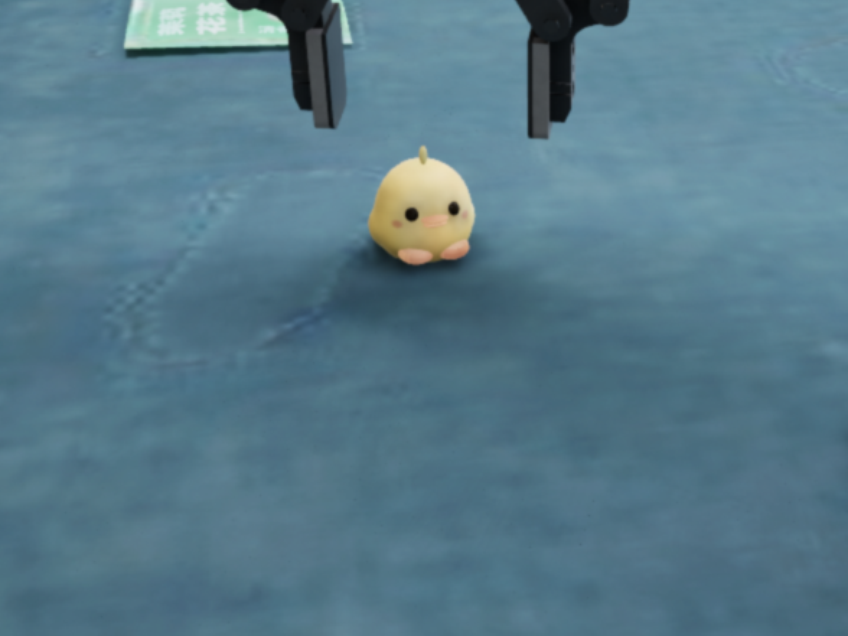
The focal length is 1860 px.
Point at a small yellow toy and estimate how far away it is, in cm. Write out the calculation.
Position in the image: (434, 198)
Edges: (382, 180), (468, 249)
Size in pixels = sqrt((468 - 382)^2 + (249 - 180)^2) = 110 px
True size ≈ 3.7 cm
Distance = focal length * true size / size in pixels = 1860 * 3.7 / 110 = 62.6 cm
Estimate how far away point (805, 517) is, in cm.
49.2
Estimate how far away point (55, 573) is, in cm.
47.1
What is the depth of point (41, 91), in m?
0.767
